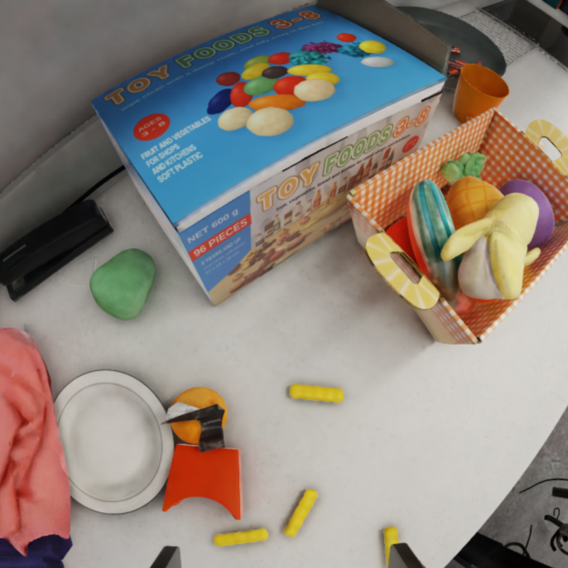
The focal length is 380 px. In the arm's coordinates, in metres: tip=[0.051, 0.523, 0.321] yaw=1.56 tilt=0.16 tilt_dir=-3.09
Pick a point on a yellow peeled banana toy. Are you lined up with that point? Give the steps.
Yellow peeled banana toy: pixel (483, 240)
Where the gripper would land: (283, 485)
Offset right in the picture ≈ 0.171 m
Offset up in the picture ≈ 0.205 m
Picture right, in the arm's axes = (cos(yaw), sin(yaw)) = (cos(1.56), sin(1.56)) = (0.011, 1.000)
Picture up, in the arm's axes = (-sin(yaw), cos(yaw)) = (-1.000, 0.011)
Move = offset right * picture right + offset up * picture up = 0.171 * (0.011, 1.000) + 0.205 * (-1.000, 0.011) = (-0.203, 0.173) m
Goal = tip + move = (0.051, 0.523) + (-0.203, 0.173) = (-0.152, 0.696) m
Distance to move = sqrt((-0.203)^2 + 0.173^2) = 0.267 m
Lined up (within 0.02 m)? 0.267 >= 0.02, so no
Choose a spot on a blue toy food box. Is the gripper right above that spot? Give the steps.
Blue toy food box: pixel (199, 149)
Where the gripper would land: (283, 485)
Offset right in the picture ≈ -0.064 m
Offset up in the picture ≈ 0.255 m
Picture right, in the arm's axes = (cos(yaw), sin(yaw)) = (cos(1.56), sin(1.56)) = (0.011, 1.000)
Picture up, in the arm's axes = (-sin(yaw), cos(yaw)) = (-1.000, 0.011)
Move = offset right * picture right + offset up * picture up = -0.064 * (0.011, 1.000) + 0.255 * (-1.000, 0.011) = (-0.256, -0.061) m
Goal = tip + move = (0.051, 0.523) + (-0.256, -0.061) = (-0.205, 0.462) m
Distance to move = sqrt((-0.256)^2 + (-0.061)^2) = 0.263 m
Lined up (within 0.02 m)? 0.263 >= 0.02, so no
